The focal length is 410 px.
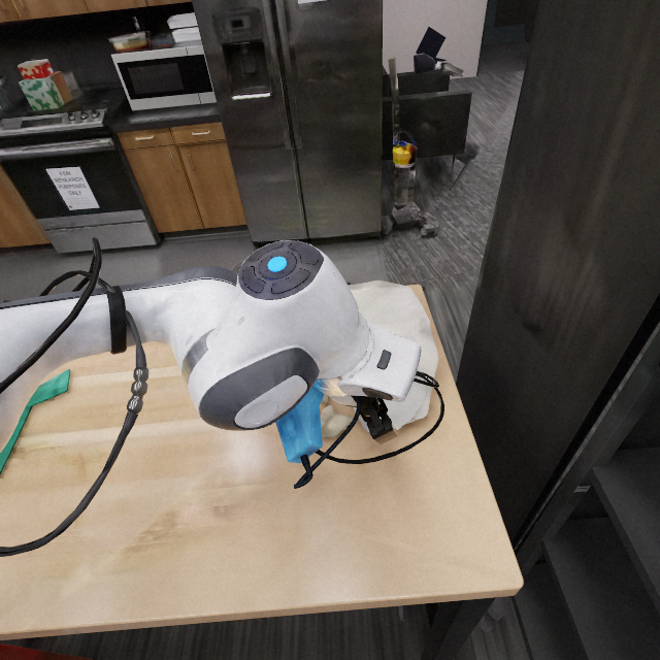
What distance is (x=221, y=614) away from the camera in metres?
0.51

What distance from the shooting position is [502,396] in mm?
1095

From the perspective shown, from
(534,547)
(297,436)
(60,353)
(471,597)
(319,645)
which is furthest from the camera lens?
(319,645)

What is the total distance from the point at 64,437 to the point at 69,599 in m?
0.28

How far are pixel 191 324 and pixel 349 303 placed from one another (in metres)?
0.14

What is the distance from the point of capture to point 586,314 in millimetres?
747

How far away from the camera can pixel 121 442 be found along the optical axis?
36.4 centimetres

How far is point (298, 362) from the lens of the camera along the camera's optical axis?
0.35 metres

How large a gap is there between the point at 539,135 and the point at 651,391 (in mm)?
476

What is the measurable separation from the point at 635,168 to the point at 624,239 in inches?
4.11

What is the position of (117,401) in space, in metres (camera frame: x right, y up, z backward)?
(-0.396, -0.133, -0.765)

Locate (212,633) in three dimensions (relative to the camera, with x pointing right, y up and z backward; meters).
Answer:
(-0.383, -0.995, -1.348)

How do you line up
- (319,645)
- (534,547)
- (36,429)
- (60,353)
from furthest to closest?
(319,645)
(534,547)
(36,429)
(60,353)

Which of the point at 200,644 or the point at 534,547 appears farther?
the point at 200,644

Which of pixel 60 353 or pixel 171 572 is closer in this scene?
pixel 60 353

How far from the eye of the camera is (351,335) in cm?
37.9

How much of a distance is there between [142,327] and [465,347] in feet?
3.29

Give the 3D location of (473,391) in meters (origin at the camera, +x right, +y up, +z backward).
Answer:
(0.434, -0.185, -1.242)

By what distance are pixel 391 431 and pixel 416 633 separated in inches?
46.67

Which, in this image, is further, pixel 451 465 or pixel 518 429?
pixel 518 429

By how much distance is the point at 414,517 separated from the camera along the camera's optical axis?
1.857 feet

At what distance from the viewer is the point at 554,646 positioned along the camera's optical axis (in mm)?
1226

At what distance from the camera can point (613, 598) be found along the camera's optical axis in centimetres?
98.2
